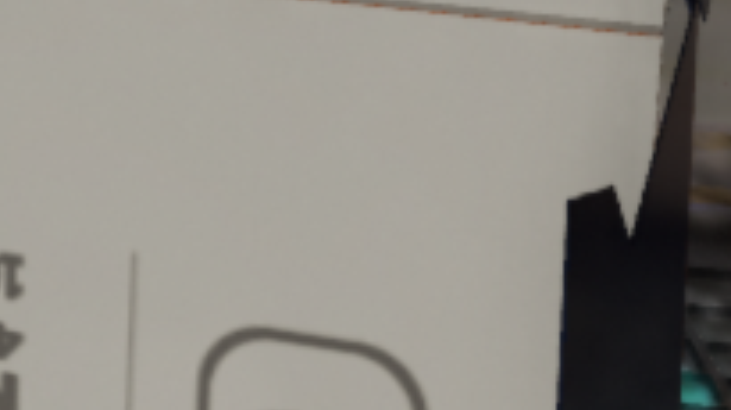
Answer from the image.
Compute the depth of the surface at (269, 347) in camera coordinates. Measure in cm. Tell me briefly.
21.7 cm, roughly.
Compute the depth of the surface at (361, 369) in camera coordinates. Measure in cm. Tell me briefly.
21.3 cm, roughly.
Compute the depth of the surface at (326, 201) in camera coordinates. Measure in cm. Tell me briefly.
21.0 cm, roughly.
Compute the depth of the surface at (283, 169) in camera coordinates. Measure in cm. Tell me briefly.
21.2 cm, roughly.
